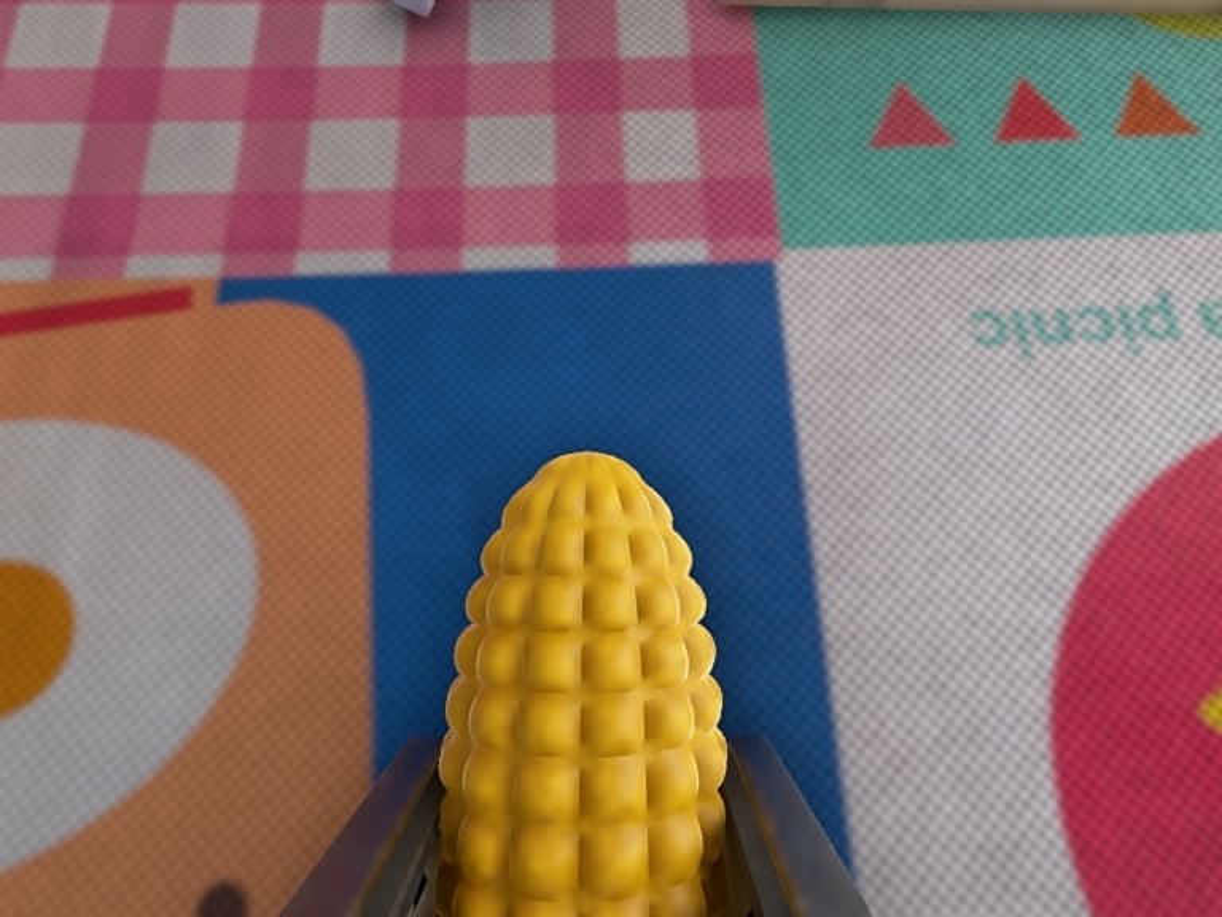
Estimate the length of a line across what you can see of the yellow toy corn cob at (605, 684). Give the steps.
Actual span: about 2.4 cm
Opposite edges: (451, 684), (717, 684)
Apparent span = 717 - 451 = 266 px
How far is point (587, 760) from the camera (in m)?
0.048
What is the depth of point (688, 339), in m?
0.103
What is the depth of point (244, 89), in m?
0.117
